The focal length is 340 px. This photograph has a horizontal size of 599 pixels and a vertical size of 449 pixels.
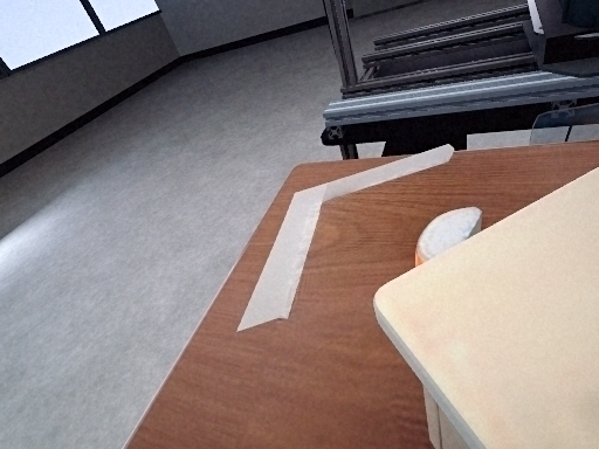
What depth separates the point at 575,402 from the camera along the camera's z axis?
0.062m

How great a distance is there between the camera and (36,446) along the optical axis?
97.4cm

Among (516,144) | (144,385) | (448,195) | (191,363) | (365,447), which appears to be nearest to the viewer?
(365,447)

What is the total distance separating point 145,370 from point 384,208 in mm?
1065

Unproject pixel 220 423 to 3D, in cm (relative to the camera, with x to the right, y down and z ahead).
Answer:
(-4.2, 10.6, 18.3)

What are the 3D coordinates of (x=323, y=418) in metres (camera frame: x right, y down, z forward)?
(0.012, 0.096, 0.170)

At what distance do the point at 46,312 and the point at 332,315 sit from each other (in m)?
1.674

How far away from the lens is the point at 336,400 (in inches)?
6.89

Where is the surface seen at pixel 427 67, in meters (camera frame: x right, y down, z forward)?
(0.213, -0.262, 0.572)

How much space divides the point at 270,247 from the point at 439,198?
0.140 meters

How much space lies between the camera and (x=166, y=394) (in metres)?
0.206

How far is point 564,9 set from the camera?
35.8 cm

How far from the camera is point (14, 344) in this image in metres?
1.349

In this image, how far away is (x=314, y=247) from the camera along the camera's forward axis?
0.268 meters

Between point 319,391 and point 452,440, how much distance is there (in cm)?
7.6

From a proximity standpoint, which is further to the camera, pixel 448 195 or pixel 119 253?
pixel 119 253

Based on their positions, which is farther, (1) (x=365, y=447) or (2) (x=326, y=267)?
(2) (x=326, y=267)

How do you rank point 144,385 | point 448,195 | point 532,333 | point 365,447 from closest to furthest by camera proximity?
point 532,333 < point 365,447 < point 448,195 < point 144,385

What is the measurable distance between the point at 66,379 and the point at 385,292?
1397mm

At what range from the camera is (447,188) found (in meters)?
0.275

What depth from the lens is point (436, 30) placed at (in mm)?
609

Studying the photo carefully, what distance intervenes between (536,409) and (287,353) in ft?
0.510

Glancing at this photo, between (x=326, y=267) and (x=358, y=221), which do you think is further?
(x=358, y=221)
